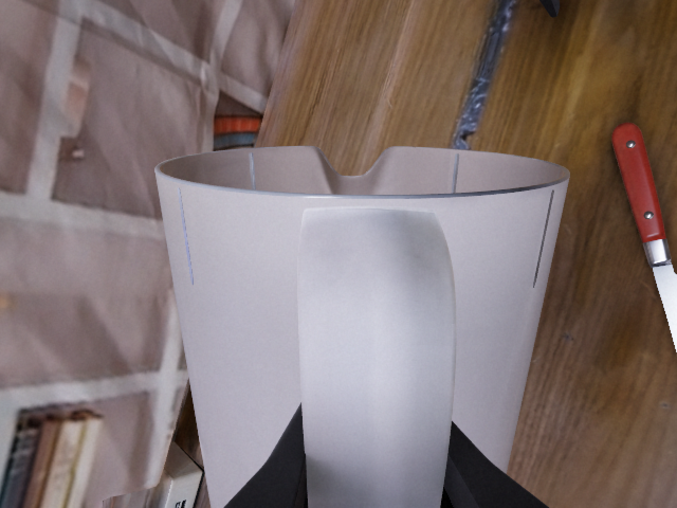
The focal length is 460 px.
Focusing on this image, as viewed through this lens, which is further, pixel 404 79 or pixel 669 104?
pixel 404 79

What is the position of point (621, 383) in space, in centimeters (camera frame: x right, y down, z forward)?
(19.2, 8.8, 31.4)

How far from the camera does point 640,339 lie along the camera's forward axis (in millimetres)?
310

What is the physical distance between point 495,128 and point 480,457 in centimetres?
34.5

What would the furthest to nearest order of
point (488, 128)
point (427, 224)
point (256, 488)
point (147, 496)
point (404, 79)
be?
1. point (147, 496)
2. point (404, 79)
3. point (488, 128)
4. point (427, 224)
5. point (256, 488)

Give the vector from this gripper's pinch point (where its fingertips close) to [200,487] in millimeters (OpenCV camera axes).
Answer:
(-176, 241, 434)

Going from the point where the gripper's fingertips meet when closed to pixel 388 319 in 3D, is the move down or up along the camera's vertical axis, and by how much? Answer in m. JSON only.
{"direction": "up", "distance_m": 0.031}

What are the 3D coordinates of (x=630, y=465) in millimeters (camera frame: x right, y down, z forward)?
(194, 140, 306)

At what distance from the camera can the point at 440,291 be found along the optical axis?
0.311 feet

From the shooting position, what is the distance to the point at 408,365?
9.0 cm

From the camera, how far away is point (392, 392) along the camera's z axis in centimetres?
9.0

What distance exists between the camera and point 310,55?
1.738 ft

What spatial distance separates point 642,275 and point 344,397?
0.997ft

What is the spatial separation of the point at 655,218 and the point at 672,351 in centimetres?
8.7

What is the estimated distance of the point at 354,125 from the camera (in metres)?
0.479

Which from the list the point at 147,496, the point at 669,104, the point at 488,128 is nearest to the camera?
the point at 669,104

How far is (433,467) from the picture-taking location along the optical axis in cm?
9.3

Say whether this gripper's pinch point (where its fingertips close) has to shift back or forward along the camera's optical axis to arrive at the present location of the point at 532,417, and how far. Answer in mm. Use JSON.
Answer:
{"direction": "forward", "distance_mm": 218}

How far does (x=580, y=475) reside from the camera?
32.3 centimetres

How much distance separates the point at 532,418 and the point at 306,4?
0.497m

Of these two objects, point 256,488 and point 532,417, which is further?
point 532,417

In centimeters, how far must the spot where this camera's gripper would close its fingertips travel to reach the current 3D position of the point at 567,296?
26.7

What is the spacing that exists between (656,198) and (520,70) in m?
0.149

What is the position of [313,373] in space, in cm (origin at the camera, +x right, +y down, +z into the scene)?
(-0.5, 2.3, 9.0)

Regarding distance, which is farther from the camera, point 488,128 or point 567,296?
point 488,128

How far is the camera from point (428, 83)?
43.1 cm
